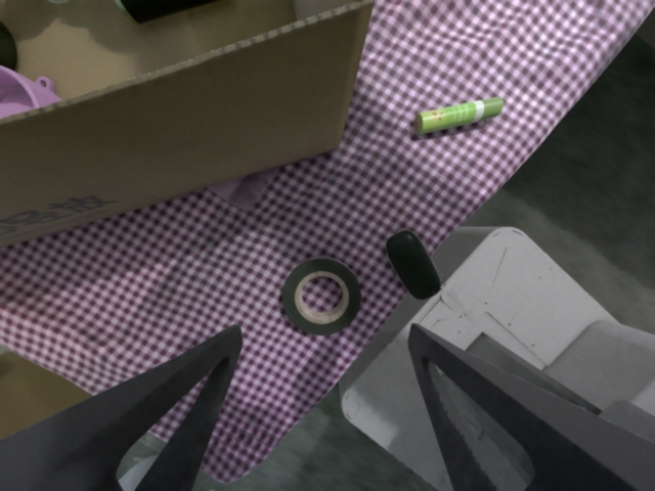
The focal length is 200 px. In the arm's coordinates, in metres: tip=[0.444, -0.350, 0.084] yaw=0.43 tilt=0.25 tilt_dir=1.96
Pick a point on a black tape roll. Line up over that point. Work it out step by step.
Black tape roll: pixel (317, 325)
Where the gripper would land: (324, 290)
Error right in the picture ≈ -0.005 m
Error up in the picture ≈ -0.024 m
Picture right, in the arm's axes = (cos(yaw), sin(yaw)) = (cos(0.43), sin(0.43)) = (0.909, 0.417)
Picture up, in the arm's axes = (-sin(yaw), cos(yaw)) = (-0.417, 0.909)
Move = error right * picture right + error up * picture up = -0.005 * (0.909, 0.417) + (-0.024) * (-0.417, 0.909) = (0.005, -0.024) m
Goal = tip + move = (0.444, -0.350) + (0.005, -0.024) = (0.449, -0.374) m
Length of the move = sqrt(0.005^2 + (-0.024)^2) = 0.025 m
Already lined up (within 0.02 m)? 0.025 >= 0.02, so no
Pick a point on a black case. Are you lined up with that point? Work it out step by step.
Black case: pixel (400, 243)
Where the gripper would land: (324, 290)
Error right in the picture ≈ 0.058 m
Error up in the picture ≈ 0.044 m
Picture right, in the arm's axes = (cos(yaw), sin(yaw)) = (cos(0.43), sin(0.43)) = (0.909, 0.417)
Picture up, in the arm's axes = (-sin(yaw), cos(yaw)) = (-0.417, 0.909)
Move = error right * picture right + error up * picture up = 0.058 * (0.909, 0.417) + 0.044 * (-0.417, 0.909) = (0.034, 0.064) m
Goal = tip + move = (0.444, -0.350) + (0.034, 0.064) = (0.478, -0.286) m
Length of the move = sqrt(0.034^2 + 0.064^2) = 0.072 m
Lined up (within 0.02 m)? 0.072 >= 0.02, so no
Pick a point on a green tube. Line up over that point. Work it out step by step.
Green tube: pixel (491, 112)
Where the gripper would land: (324, 290)
Error right in the picture ≈ 0.121 m
Error up in the picture ≈ 0.146 m
Picture right, in the arm's axes = (cos(yaw), sin(yaw)) = (cos(0.43), sin(0.43)) = (0.909, 0.417)
Picture up, in the arm's axes = (-sin(yaw), cos(yaw)) = (-0.417, 0.909)
Move = error right * picture right + error up * picture up = 0.121 * (0.909, 0.417) + 0.146 * (-0.417, 0.909) = (0.049, 0.183) m
Goal = tip + move = (0.444, -0.350) + (0.049, 0.183) = (0.493, -0.167) m
Length of the move = sqrt(0.049^2 + 0.183^2) = 0.189 m
Already lined up (within 0.02 m)? 0.189 >= 0.02, so no
